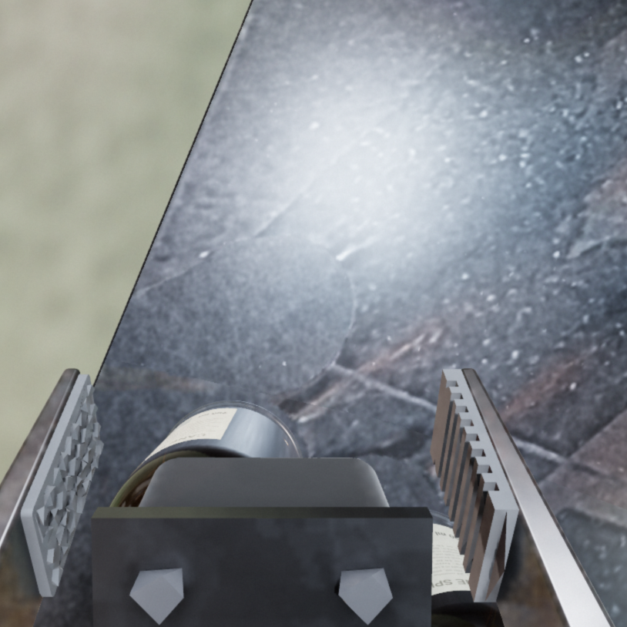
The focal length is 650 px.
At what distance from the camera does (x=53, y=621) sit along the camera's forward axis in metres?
0.43

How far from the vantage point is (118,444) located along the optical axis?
1.409 feet

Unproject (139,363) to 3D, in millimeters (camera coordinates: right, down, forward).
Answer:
(-116, 33, 430)

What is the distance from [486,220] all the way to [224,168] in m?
0.18

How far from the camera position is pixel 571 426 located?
1.442ft

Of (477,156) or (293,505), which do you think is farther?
(477,156)

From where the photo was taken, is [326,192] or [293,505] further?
[326,192]

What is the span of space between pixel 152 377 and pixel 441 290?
0.20m

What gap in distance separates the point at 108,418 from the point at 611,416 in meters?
0.33

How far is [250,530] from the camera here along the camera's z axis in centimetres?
5.3

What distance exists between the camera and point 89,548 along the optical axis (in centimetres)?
42.9

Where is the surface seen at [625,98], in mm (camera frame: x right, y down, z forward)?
(208, -144, 439)

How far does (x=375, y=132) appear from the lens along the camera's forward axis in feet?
1.42

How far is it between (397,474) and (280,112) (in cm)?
25.1

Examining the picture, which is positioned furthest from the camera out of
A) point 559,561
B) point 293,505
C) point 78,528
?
point 78,528

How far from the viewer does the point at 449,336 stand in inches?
17.18

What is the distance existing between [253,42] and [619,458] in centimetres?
36.5

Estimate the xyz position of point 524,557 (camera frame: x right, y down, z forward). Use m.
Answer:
(0.034, 0.039, 0.110)

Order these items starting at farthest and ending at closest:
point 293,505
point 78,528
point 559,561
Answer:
point 78,528 → point 559,561 → point 293,505

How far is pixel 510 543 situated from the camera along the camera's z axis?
0.11m

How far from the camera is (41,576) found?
0.381 ft

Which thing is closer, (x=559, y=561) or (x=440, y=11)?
(x=559, y=561)
